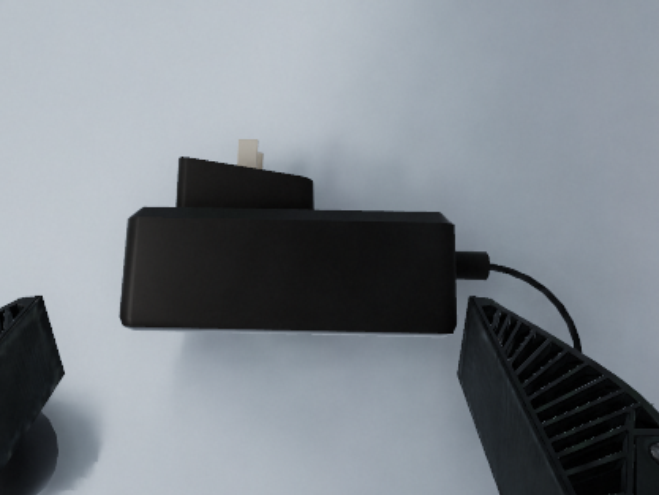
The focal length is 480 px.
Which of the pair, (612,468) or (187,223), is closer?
(612,468)

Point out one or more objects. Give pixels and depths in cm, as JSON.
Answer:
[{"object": "thin black wire", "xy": [527, 279], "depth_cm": 14.5}, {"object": "black power adapter", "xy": [383, 274], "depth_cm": 12.1}]

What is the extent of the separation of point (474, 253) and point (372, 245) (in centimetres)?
3.9

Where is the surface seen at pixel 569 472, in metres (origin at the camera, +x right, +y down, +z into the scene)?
(0.039, 0.036, 0.079)

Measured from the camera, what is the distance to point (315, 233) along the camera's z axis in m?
0.122

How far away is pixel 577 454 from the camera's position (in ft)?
0.274

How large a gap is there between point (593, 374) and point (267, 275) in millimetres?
75

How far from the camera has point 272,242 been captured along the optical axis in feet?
0.400

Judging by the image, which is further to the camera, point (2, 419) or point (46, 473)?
point (46, 473)

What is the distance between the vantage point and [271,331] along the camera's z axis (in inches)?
4.77

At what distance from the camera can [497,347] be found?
10.5 cm

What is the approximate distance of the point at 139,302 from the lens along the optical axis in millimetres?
120

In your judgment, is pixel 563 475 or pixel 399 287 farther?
pixel 399 287

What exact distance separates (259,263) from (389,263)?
0.108ft

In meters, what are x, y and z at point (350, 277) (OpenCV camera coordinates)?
(0.005, 0.008, 0.121)

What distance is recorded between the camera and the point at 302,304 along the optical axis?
120 millimetres

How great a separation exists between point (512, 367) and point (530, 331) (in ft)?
0.043

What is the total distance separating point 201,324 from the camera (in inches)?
4.72
